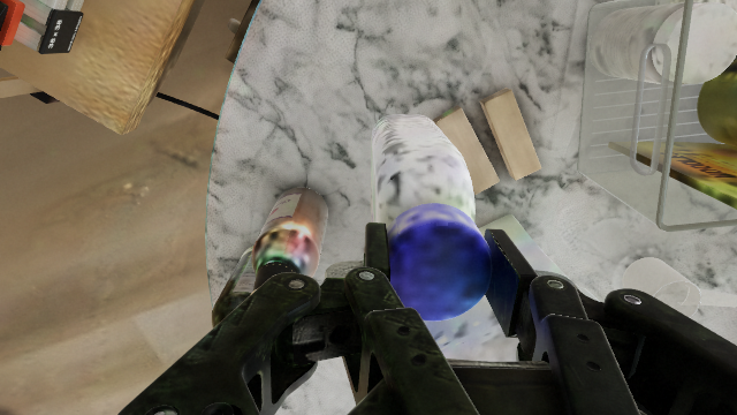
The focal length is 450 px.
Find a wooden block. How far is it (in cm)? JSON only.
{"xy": [511, 138], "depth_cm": 38.3}
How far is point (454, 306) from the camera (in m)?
0.159
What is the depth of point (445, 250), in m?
0.151
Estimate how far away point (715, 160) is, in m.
0.334
